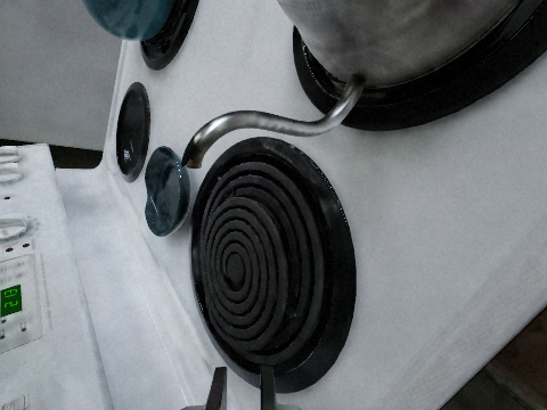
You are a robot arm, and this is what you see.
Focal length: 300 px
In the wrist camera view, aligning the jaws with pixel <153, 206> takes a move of 0.150 m to the left and 0.089 m up.
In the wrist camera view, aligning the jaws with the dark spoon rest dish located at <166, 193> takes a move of 0.124 m to the left and 0.110 m up.
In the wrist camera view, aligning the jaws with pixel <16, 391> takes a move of 0.208 m to the left and 0.074 m down.
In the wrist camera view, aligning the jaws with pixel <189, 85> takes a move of 0.083 m to the left and 0.254 m up.
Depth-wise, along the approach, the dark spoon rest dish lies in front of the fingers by 0.288 m.
